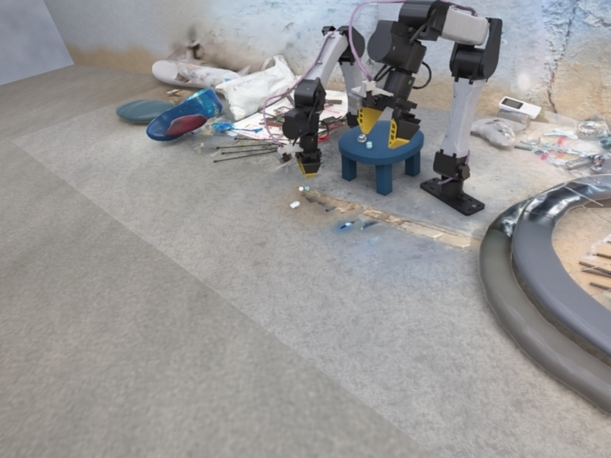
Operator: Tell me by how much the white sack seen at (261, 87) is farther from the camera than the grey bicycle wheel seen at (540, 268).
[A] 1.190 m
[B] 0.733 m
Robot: A
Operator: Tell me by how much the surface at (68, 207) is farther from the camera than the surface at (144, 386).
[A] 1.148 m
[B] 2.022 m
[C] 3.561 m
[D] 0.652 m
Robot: D
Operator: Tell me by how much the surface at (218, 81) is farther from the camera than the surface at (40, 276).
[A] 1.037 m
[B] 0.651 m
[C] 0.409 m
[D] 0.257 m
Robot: A
